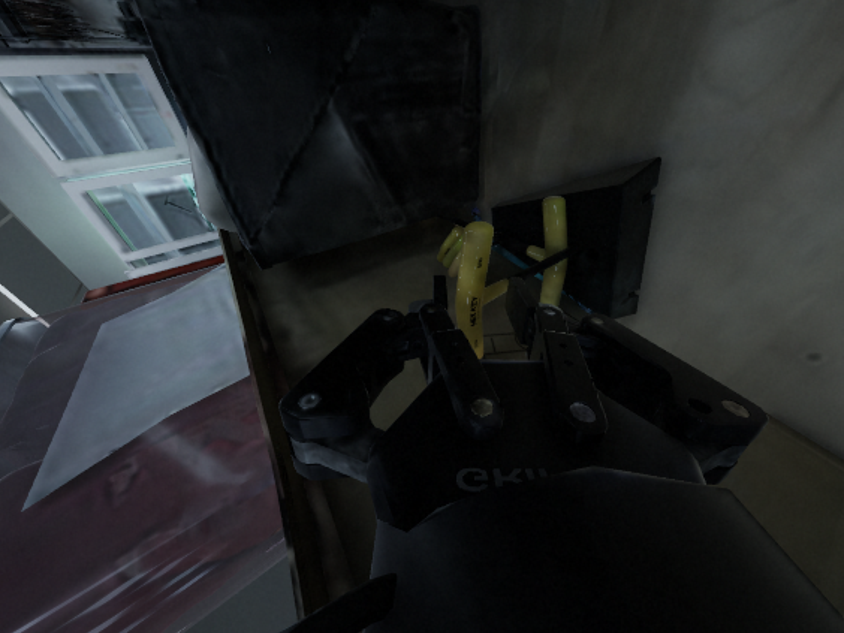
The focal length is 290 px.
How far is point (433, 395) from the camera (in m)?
0.085
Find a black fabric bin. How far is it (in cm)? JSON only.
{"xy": [334, 160], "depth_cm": 30.3}
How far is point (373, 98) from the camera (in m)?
0.303
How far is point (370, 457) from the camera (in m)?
0.072
